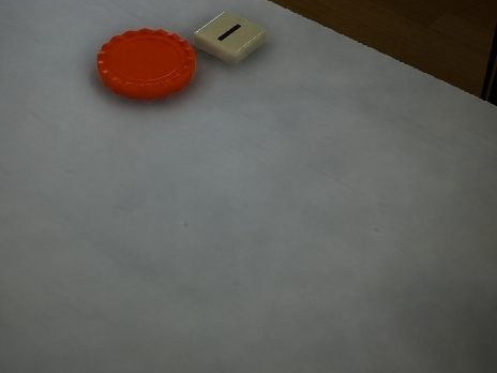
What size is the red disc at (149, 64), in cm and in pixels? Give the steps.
True size ~ 3.2 cm
Edge pixels: (96, 64), (196, 64)
Apparent size = 196 - 96 = 100 px
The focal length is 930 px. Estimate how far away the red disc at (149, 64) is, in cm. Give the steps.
Depth = focal length * true size / apparent size = 930 * 3.2 / 100 = 29.8 cm
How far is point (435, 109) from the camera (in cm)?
29.8
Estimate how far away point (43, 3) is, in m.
0.336
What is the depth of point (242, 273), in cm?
24.9
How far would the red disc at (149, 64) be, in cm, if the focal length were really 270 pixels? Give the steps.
Depth = focal length * true size / apparent size = 270 * 3.2 / 100 = 8.6 cm
